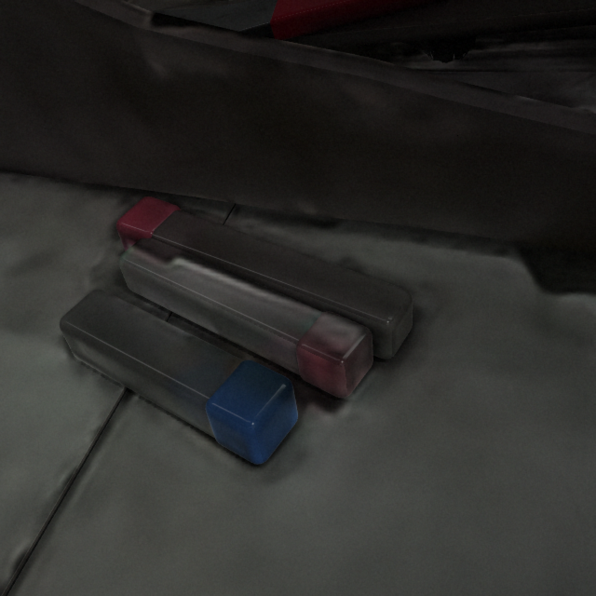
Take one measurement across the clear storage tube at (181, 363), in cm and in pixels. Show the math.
Physical size ≈ 2.0 cm
Edge pixels: (158, 405), (197, 337)
Apparent size = √((197 − 158)² + (405 − 337)²) = 78 px
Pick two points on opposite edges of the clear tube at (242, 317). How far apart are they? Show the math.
Physical size ≈ 1.7 cm
Edge pixels: (231, 340), (259, 284)
Apparent size = √((259 − 231)² + (340 − 284)²) = 63 px
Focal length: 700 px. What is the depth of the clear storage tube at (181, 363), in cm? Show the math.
Depth = focal length × physical size / apparent size = 700 × 2.0 / 78 = 17.9 cm
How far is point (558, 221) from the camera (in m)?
0.176
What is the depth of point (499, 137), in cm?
15.4
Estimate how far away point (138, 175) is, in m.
0.226
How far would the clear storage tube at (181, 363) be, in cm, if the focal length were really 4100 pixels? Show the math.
Depth = focal length × physical size / apparent size = 4100 × 2.0 / 78 = 105.1 cm
